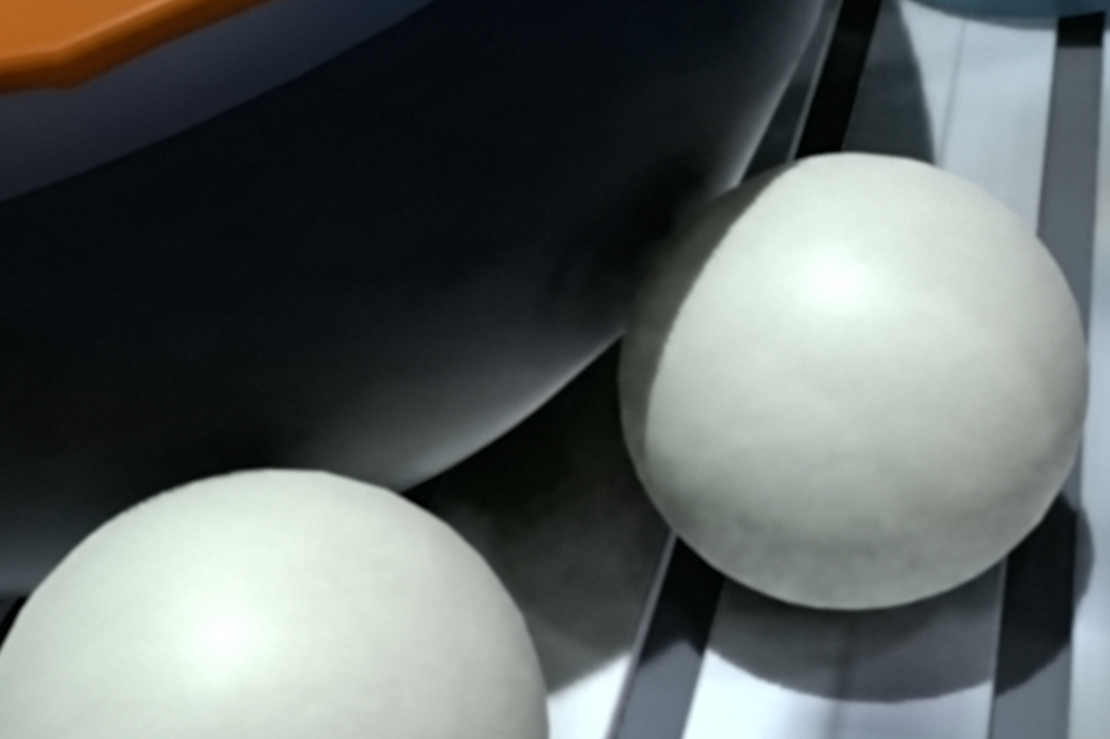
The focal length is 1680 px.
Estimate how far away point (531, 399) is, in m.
0.23
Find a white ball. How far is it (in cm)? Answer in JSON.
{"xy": [925, 348], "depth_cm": 18.2}
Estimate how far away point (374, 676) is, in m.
0.15
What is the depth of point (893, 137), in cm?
30.8
